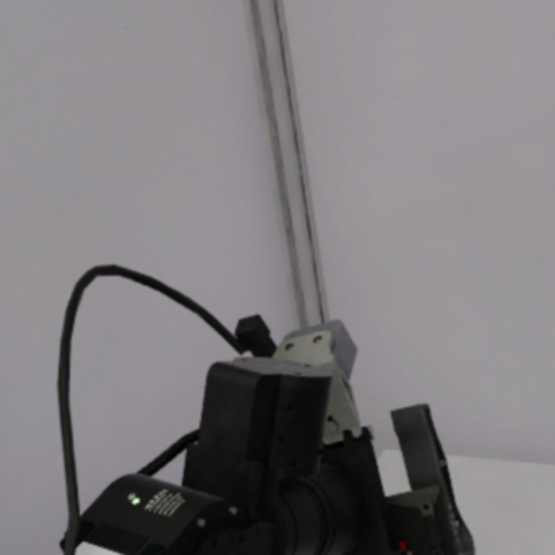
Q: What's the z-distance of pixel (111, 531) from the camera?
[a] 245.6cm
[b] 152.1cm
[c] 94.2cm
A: [c]
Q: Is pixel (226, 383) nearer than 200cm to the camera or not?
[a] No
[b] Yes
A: [b]
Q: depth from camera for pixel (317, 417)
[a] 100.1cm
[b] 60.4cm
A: [a]
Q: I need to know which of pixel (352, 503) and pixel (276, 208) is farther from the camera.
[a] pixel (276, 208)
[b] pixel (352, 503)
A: [a]
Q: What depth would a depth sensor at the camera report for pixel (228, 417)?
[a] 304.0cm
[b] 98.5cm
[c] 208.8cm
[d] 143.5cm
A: [b]
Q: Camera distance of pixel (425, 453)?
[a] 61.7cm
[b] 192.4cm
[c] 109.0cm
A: [c]
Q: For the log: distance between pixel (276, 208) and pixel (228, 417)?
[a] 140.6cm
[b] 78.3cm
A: [b]
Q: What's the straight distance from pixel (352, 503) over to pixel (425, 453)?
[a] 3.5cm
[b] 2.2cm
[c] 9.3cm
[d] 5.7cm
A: [d]
